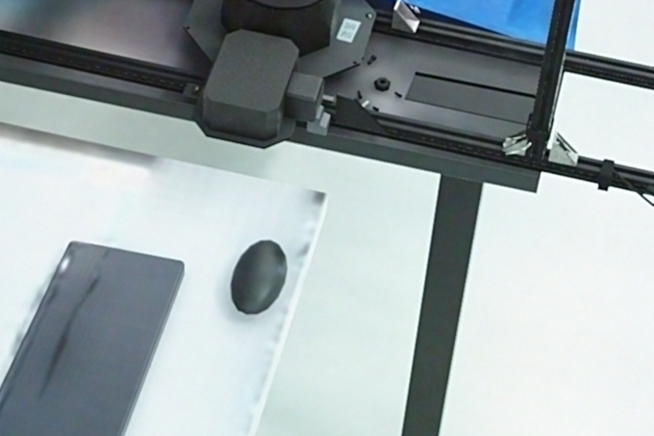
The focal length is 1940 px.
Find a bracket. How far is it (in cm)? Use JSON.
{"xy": [406, 17], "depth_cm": 220.3}
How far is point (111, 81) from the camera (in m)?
2.17
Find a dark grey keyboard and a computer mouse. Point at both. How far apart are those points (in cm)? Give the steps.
Dark grey keyboard: at (72, 351), depth ≈ 190.9 cm
Computer mouse: at (265, 269), depth ≈ 196.0 cm
Gap across the image ≈ 20.7 cm
Depth gap = 196.0 − 190.9 = 5.1 cm
Total distance = √(gap across the image² + depth gap²) = √(20.7² + 5.1²) = 21.3 cm
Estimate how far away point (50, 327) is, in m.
1.93
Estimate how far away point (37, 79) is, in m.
2.18
